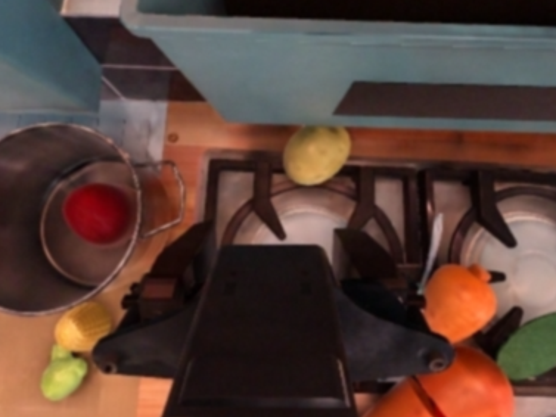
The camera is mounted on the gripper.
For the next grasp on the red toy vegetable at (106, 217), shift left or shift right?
From what I can see, left.
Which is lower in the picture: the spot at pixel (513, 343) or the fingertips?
The spot at pixel (513, 343) is lower in the picture.
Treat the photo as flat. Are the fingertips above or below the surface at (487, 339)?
The fingertips appear above the surface at (487, 339) in the photo.
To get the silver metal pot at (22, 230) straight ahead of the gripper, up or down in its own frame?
The gripper should go down.
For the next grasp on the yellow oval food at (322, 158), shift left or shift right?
From what I can see, right.
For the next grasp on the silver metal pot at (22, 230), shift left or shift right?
From what I can see, left.
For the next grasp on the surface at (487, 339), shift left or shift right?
From what I can see, right.
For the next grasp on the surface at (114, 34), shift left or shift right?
From what I can see, left.
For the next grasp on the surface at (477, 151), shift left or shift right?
From what I can see, right.
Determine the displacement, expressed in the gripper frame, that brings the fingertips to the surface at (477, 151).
Move the gripper 142 mm right, 13 mm up and 103 mm forward.
